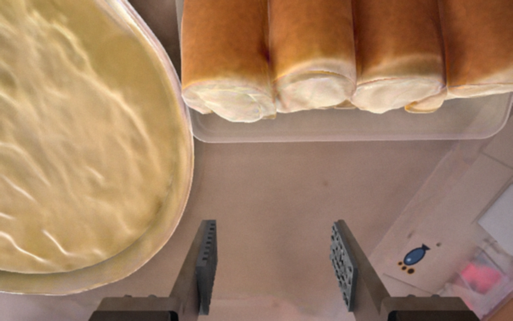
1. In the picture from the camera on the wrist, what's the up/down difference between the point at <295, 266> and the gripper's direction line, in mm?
96 mm down
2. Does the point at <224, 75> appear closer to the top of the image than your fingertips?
Yes
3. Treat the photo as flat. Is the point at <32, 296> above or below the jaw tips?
Below
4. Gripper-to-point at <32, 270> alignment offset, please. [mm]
198 mm left, then 88 mm down
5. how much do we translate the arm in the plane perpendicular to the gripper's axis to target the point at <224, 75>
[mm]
25 mm left, then 79 mm up
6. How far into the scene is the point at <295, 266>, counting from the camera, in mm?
~318 mm
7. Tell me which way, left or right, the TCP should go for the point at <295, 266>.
Right
